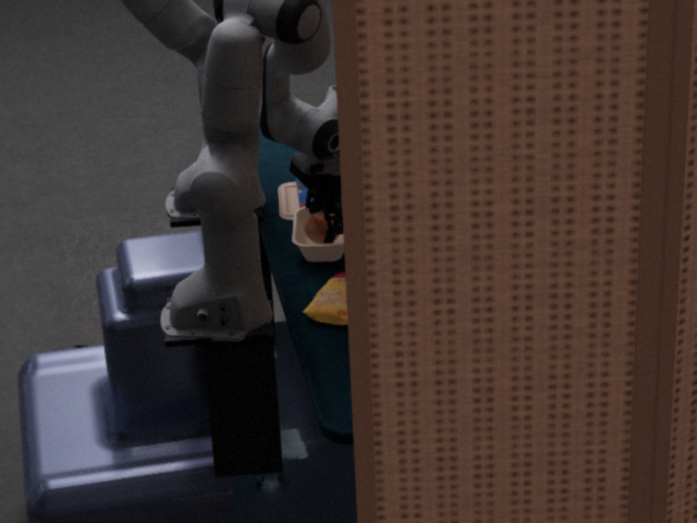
From the viewpoint of this photo, the spot at pixel (x=437, y=136) is 2.75 m away.
Checking the round orange-brown fruit at (x=315, y=232) against the spot at pixel (x=501, y=359), the farther from the camera turns out to be the round orange-brown fruit at (x=315, y=232).
From the lens, the spot at pixel (x=575, y=355) is about 2.95 m away.
From the viewpoint of this photo, the spot at pixel (x=389, y=448) is 3.03 m away.
Judging by eye, the spot at pixel (x=302, y=4) is 3.34 m from the camera.
Of the spot at pixel (x=66, y=488) and the spot at pixel (x=590, y=99), the more remote from the camera is the spot at pixel (x=66, y=488).
Straight-line distance, the spot at pixel (x=437, y=136) to the round orange-brown fruit at (x=315, y=232): 1.15 m.
As the crow flies, the spot at pixel (x=66, y=488) to the spot at pixel (x=302, y=4) is 1.15 m.
